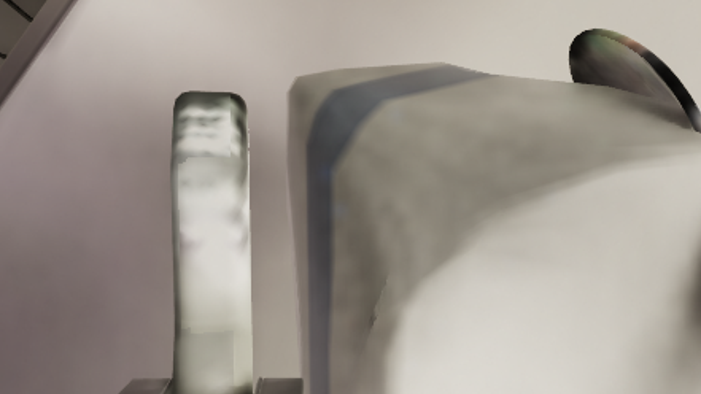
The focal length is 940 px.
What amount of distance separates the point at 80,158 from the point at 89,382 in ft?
0.25

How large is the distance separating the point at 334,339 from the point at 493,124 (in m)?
0.06

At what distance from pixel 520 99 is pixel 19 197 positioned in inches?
6.08

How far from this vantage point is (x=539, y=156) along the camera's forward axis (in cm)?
17.7

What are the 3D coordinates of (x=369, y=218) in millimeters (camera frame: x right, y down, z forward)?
(4, 4, 183)

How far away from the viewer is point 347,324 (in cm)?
19.6

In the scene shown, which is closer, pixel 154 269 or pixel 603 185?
pixel 603 185

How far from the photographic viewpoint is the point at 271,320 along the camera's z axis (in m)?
0.34

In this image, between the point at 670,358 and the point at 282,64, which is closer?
the point at 670,358

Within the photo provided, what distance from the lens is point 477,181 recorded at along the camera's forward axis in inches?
6.82

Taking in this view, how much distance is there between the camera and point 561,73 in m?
0.40

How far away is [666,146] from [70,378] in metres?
0.20

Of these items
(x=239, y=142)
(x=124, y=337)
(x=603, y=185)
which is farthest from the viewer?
(x=124, y=337)

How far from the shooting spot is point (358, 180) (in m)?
0.19

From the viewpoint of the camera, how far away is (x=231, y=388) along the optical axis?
138 mm

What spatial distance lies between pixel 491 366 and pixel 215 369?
5.8 cm

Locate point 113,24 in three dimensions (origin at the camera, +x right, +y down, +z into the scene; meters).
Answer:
(-0.072, -0.053, 0.283)

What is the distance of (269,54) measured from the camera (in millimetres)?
317

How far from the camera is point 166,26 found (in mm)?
293

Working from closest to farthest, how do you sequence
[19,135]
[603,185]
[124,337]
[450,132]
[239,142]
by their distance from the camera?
1. [239,142]
2. [603,185]
3. [450,132]
4. [19,135]
5. [124,337]

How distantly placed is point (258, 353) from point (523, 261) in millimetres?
188

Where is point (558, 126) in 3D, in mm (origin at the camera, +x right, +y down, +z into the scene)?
(41, -14, 188)

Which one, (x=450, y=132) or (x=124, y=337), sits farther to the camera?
(x=124, y=337)
